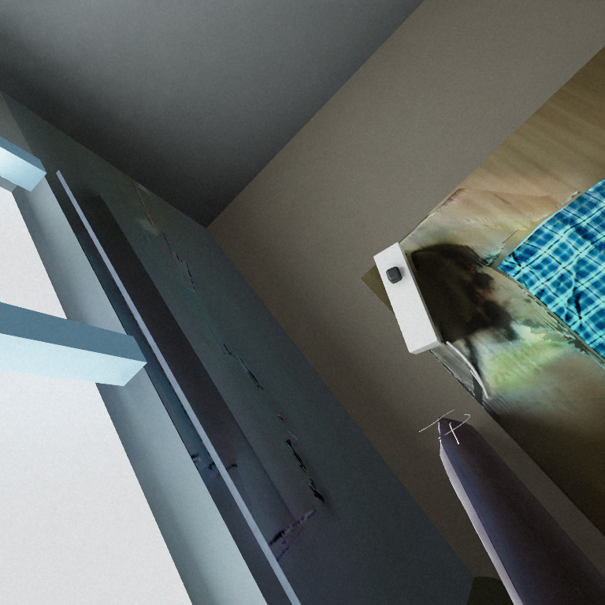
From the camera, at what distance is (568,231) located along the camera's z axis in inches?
28.20

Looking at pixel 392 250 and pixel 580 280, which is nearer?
pixel 580 280

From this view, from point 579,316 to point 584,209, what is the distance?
0.181 meters

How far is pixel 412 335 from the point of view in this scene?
2.457 ft

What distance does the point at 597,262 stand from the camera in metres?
0.687

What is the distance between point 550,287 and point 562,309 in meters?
0.042

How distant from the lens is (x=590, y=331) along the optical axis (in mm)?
668

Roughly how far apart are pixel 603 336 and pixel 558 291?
0.092 meters

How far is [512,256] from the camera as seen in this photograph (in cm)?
74.1

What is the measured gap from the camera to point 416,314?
2.462 feet

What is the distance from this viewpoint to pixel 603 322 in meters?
0.664

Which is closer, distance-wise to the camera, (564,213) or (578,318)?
(578,318)

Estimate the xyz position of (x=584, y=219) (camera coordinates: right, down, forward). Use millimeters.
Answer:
(460, -136, 712)

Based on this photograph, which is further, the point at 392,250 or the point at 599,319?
the point at 392,250

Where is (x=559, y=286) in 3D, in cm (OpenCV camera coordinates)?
(41.4, -2.6, 70.2)

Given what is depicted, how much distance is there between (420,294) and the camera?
0.768 meters

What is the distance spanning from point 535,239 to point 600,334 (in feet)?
0.592
